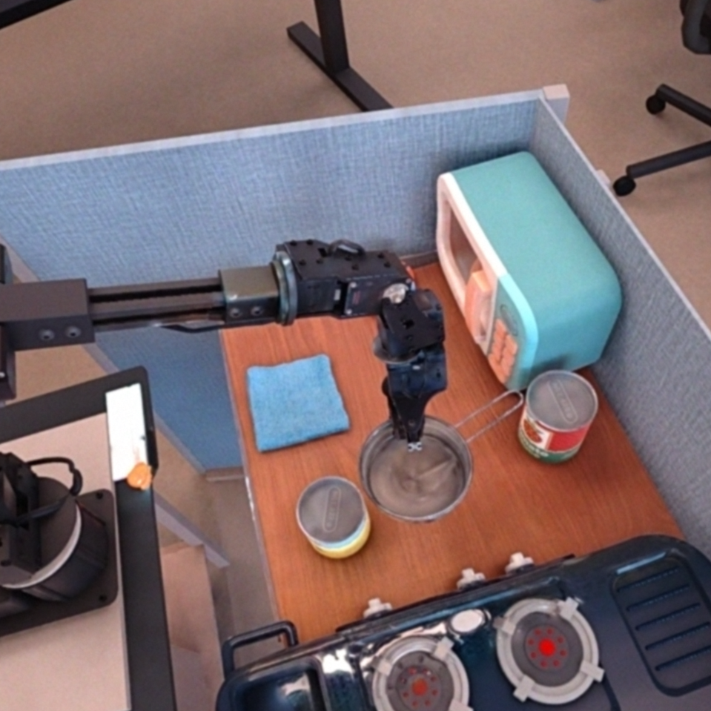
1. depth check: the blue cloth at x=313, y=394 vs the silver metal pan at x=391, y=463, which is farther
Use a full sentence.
Of the blue cloth at x=313, y=394 and the silver metal pan at x=391, y=463, the one with the larger depth is the blue cloth.
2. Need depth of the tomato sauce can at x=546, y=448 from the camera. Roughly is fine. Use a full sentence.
The estimated depth of the tomato sauce can at x=546, y=448 from the camera is 62 cm.
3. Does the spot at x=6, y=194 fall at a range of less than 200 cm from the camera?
yep
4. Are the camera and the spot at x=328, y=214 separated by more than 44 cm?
yep
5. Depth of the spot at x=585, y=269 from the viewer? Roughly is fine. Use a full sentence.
From the lens, the spot at x=585, y=269 is about 59 cm away.
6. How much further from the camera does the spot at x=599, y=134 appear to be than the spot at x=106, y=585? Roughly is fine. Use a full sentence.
The distance from the camera to the spot at x=599, y=134 exceeds that to the spot at x=106, y=585 by 129 cm.
